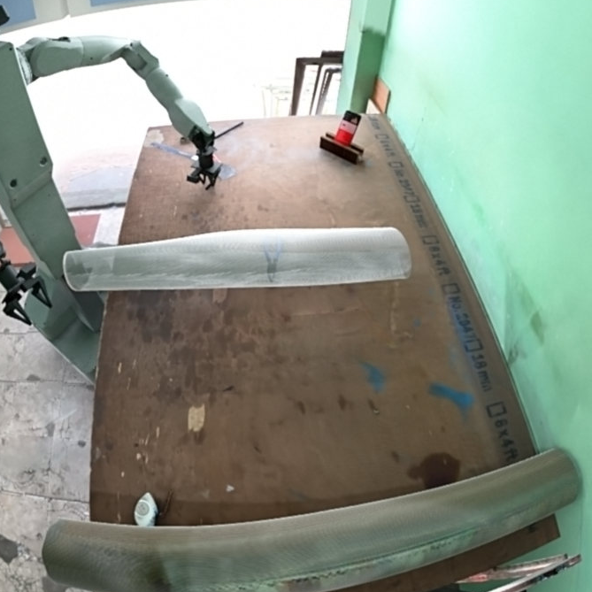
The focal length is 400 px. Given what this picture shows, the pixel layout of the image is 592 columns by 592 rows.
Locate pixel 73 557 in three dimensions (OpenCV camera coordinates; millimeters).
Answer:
(-439, 544, 602)

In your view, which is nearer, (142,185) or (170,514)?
(170,514)

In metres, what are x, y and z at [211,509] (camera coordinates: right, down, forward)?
(-0.198, 0.515, 0.852)

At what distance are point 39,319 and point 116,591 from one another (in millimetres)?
1393

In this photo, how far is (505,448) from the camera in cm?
94.9

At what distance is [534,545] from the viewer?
2.574 feet

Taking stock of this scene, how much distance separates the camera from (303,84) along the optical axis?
7.297 feet

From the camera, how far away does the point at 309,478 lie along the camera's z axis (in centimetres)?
91.1

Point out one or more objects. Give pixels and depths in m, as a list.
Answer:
- whitish mesh roll [271,260]: 1.122 m

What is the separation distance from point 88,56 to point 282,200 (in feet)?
2.871

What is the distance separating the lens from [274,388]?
1042 millimetres

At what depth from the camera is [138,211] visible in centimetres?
138.5

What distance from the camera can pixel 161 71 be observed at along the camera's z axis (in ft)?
3.921

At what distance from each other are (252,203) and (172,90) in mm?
509

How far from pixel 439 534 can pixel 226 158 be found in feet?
4.953

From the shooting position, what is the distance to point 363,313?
3.895 feet

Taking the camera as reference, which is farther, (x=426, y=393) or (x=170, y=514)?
(x=426, y=393)

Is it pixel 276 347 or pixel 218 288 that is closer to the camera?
pixel 276 347
